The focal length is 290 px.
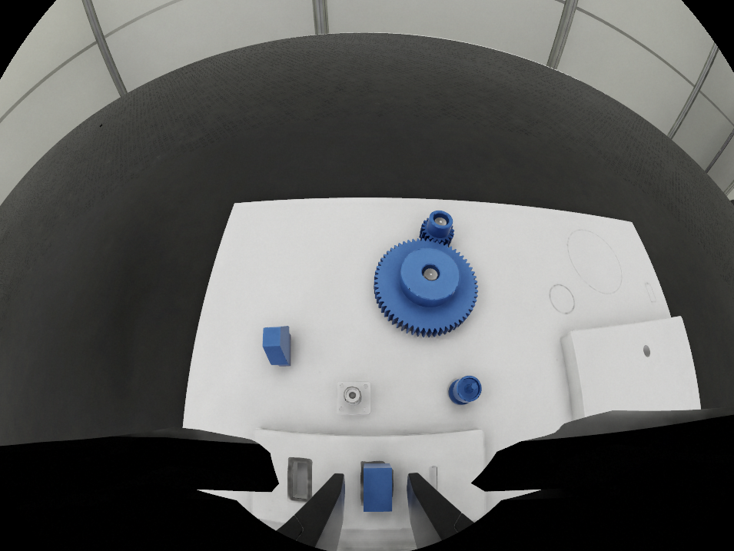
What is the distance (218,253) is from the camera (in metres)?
0.188

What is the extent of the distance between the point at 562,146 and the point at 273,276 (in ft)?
1.161

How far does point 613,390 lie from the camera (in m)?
0.122

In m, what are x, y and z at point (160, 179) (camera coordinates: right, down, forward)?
(-0.225, -0.105, 0.247)

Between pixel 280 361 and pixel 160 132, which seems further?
pixel 160 132

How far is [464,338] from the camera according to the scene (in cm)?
15.7

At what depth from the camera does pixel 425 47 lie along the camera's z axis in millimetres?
432

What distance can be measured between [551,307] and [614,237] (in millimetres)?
124

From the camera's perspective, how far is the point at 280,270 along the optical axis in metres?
0.180

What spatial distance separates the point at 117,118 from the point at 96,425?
584 mm

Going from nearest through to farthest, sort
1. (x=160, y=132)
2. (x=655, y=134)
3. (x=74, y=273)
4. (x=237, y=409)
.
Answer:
(x=237, y=409) → (x=74, y=273) → (x=160, y=132) → (x=655, y=134)

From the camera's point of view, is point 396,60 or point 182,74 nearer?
point 396,60

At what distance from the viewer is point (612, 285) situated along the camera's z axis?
6.81 inches

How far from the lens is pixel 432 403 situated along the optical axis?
5.50 inches

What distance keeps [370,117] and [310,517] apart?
1.085ft

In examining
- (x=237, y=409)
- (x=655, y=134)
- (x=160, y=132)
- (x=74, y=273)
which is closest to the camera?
(x=237, y=409)

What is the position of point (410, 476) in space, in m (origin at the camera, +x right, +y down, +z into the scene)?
(0.017, 0.079, 0.093)

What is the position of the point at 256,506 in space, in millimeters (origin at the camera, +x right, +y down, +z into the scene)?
(-55, 114, 104)

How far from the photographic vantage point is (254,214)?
20.5 centimetres

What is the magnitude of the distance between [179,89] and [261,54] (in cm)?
17.5

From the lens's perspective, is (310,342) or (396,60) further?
(396,60)

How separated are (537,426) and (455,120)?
0.305 metres

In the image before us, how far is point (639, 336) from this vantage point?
137 millimetres
